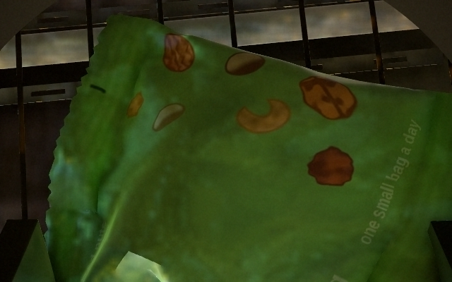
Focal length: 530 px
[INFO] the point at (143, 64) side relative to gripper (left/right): left
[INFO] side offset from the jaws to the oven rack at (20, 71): 58 mm to the left
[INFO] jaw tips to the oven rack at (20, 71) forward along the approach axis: 33 mm
